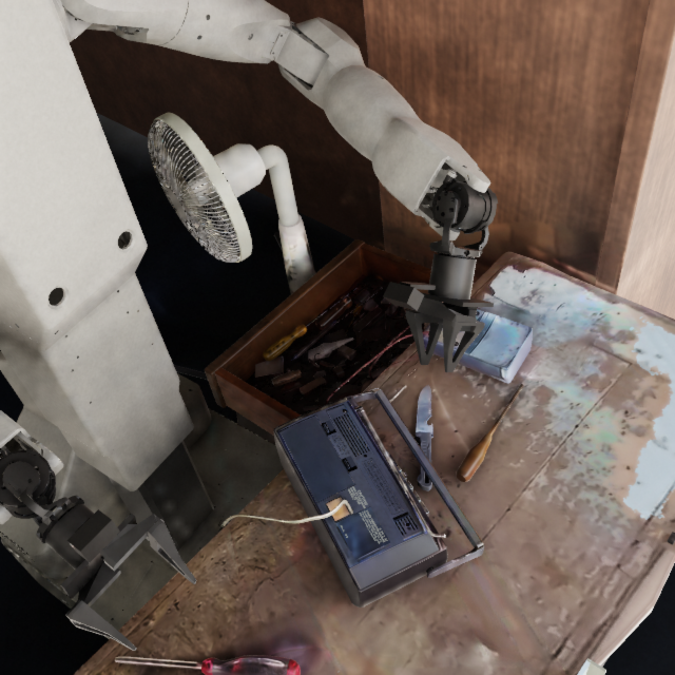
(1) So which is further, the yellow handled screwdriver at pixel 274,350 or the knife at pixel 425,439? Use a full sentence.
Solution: In terms of distance to the camera, between the yellow handled screwdriver at pixel 274,350 and the knife at pixel 425,439 the larger belongs to the yellow handled screwdriver.
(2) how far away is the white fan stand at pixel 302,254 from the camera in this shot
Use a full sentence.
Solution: The white fan stand at pixel 302,254 sits 1.633 meters from the camera.
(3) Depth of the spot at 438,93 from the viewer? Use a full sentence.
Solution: From the lens, the spot at 438,93 is about 1.287 meters away.
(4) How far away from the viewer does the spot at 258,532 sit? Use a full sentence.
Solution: Measured from the camera, the spot at 258,532 is 1.030 meters away.
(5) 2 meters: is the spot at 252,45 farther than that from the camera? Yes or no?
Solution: no
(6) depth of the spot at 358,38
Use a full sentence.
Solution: Along the camera's viewing axis, the spot at 358,38 is 1.947 meters out.
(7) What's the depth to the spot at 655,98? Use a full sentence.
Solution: The depth of the spot at 655,98 is 1.016 meters.
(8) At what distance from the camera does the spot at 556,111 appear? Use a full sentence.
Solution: From the lens, the spot at 556,111 is about 1.149 meters away.
